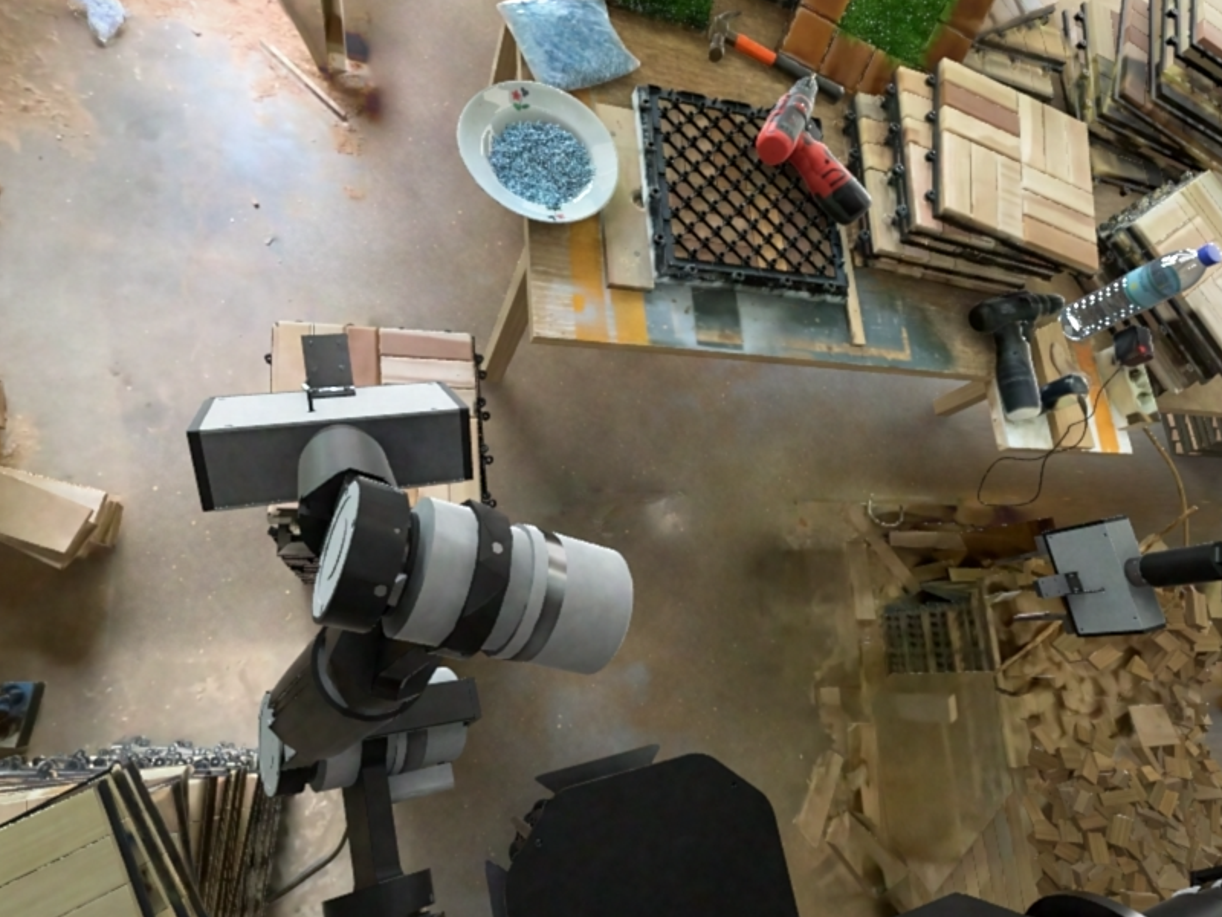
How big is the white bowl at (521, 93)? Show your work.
Real size ≈ 21.8 cm
Edges: (461, 113), (615, 190)
Apparent size = √((615 − 461)² + (190 − 113)²) = 172 px
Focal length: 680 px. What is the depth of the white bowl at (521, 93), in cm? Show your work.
Distance = focal length × real size ÷ apparent size = 680 × 21.8 ÷ 172 = 86.2 cm
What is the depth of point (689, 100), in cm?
100.7
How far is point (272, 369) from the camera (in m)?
0.98
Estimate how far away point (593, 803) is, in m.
1.20
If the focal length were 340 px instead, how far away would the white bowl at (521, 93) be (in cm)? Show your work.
Distance = focal length × real size ÷ apparent size = 340 × 21.8 ÷ 172 = 43.1 cm
